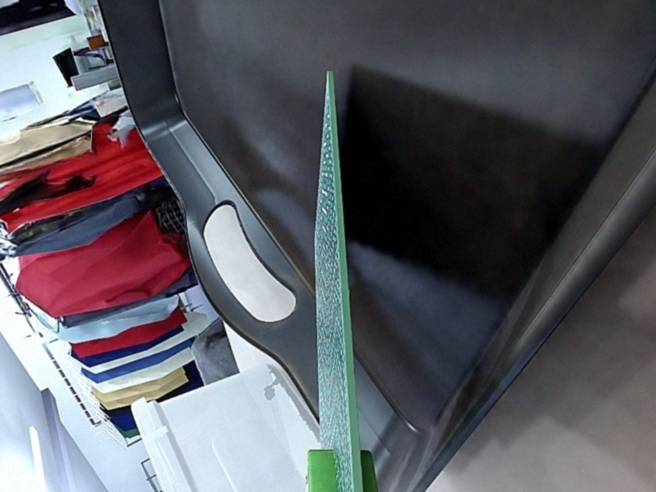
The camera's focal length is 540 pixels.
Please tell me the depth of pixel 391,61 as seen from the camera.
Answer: ~13.5 centimeters
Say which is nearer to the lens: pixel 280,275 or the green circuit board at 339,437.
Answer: The green circuit board at 339,437
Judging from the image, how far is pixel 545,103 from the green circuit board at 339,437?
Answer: ~7.6 centimeters
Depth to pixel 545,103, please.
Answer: ~10.2 centimeters
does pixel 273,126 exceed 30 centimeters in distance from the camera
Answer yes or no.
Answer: No
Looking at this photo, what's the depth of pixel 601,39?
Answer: ~8.8 centimeters
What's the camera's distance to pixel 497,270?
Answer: ~13.4 centimeters
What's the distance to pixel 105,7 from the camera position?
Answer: ~28.3 centimeters
